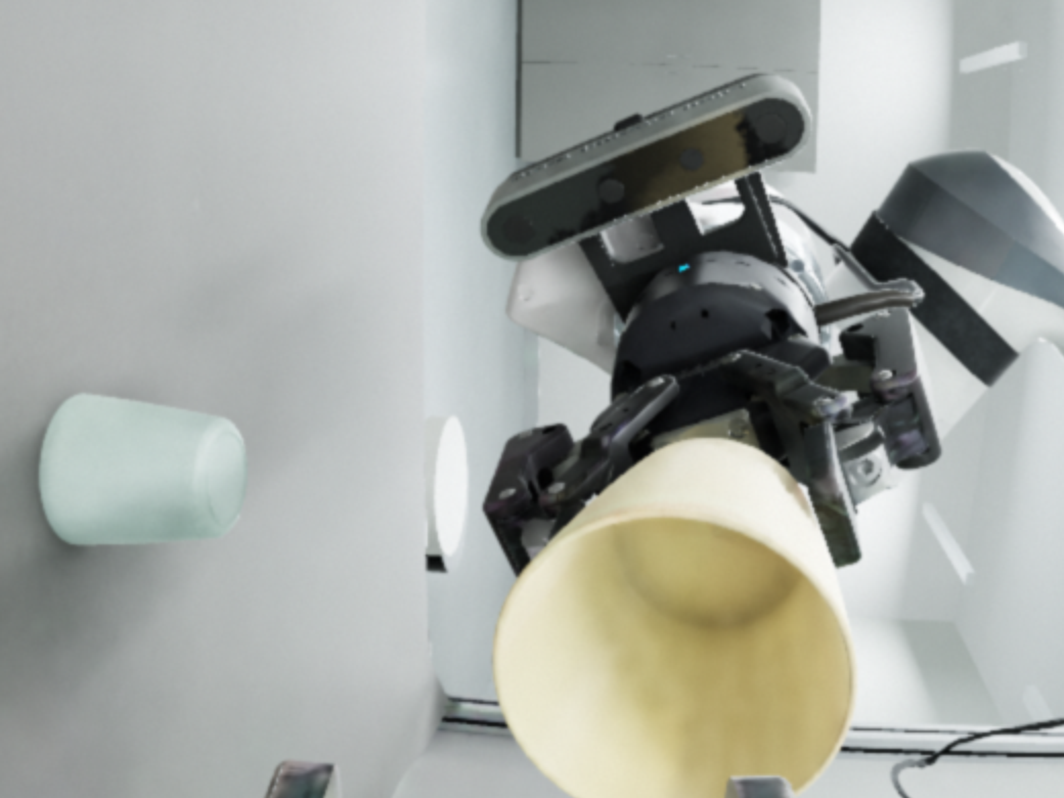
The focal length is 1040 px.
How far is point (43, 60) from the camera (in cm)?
41.3
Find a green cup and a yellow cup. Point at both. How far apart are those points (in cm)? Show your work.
Green cup: at (183, 475), depth: about 44.5 cm
Yellow cup: at (733, 666), depth: about 26.6 cm
Gap in the image plane: about 21.6 cm
Depth gap = 44.5 - 26.6 = 17.9 cm
Distance = sqrt(gap in the image plane^2 + depth gap^2) = sqrt(21.6^2 + 17.9^2) = 28.1 cm
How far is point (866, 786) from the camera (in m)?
1.19
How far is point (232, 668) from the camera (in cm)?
68.3
